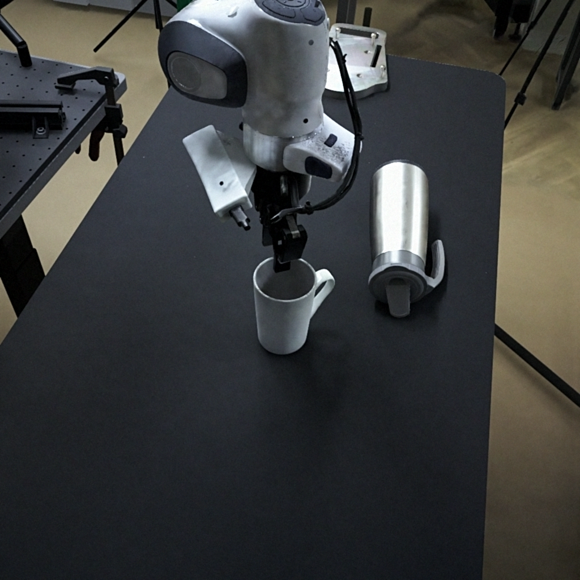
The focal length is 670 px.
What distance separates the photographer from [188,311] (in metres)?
1.003

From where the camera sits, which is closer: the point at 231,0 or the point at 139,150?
the point at 231,0

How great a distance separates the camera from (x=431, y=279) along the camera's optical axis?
1.024 m

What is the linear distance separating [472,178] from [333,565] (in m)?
0.755

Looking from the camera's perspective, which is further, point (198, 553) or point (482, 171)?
point (482, 171)

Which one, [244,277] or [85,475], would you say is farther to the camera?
[244,277]

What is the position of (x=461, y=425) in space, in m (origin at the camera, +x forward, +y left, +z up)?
(0.896, -0.229, -0.181)

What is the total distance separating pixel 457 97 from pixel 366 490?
912mm

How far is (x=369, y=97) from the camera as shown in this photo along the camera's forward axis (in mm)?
1397

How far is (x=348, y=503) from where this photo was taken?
0.818 metres

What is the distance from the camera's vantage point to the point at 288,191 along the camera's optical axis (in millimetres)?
772

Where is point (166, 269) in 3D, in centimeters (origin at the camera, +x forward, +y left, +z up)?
(105.7, 19.3, 3.2)

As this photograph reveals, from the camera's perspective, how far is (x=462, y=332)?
3.278ft

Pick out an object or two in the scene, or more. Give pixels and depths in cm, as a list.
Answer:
- white mug [278,326]: 90.2 cm
- tall lidded container [404,238]: 100.3 cm

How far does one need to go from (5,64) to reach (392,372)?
0.975 m

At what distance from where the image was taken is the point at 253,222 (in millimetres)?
1136

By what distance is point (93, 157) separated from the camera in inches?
54.05

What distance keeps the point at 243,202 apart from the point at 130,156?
0.603m
